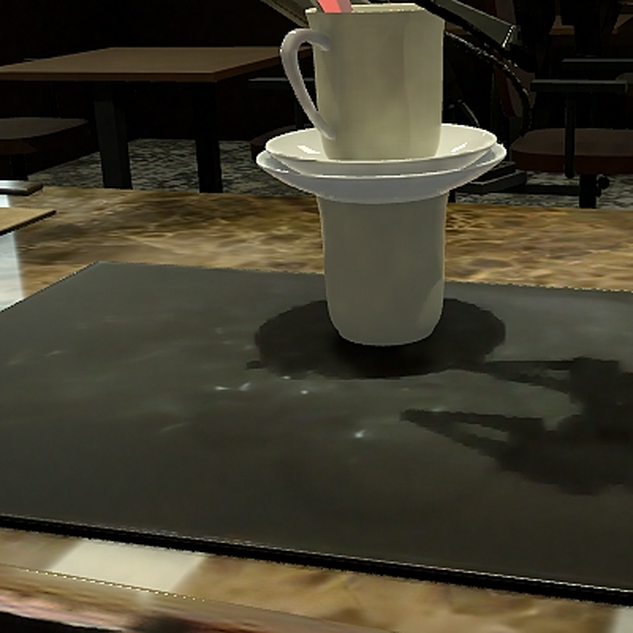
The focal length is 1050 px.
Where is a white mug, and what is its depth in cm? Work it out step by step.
Position in the image: (374, 265)
Opposite edges: (324, 271), (444, 268)
Size in pixels = sqrt((444 - 324)^2 + (271 - 268)^2) = 120 px
True size: about 7.8 cm
Depth = focal length * true size / size in pixels = 1050 * 7.8 / 120 = 68.2 cm
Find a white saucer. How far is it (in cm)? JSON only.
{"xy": [410, 190], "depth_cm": 61.9}
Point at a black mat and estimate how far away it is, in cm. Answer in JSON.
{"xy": [157, 372], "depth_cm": 65.3}
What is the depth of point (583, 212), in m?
1.039
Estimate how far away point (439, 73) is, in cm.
64.6
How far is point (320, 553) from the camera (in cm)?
45.1
